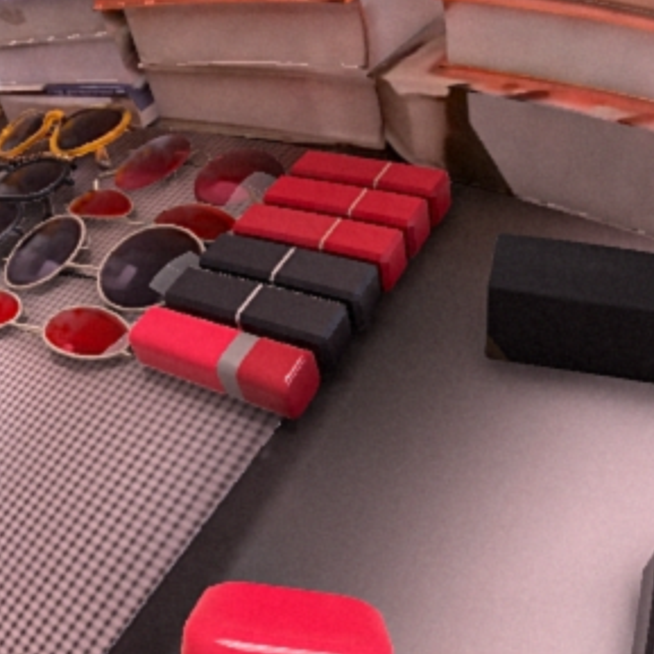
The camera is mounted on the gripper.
**Question:** Okay, the red lipstick at (245, 369) versus point (381, 78): which one's closer to the camera?
**Answer:** red lipstick at (245, 369)

**Question:** Which one's nearer, point (650, 7) or point (453, 53)?
**Answer:** point (650, 7)

**Question:** What depth would a depth sensor at the camera report for point (132, 114) (centimeters)?
**Answer:** 40.5

**Question:** Checking: how far is point (437, 114) from my camera right now (centimeters)?
**Answer:** 29.3

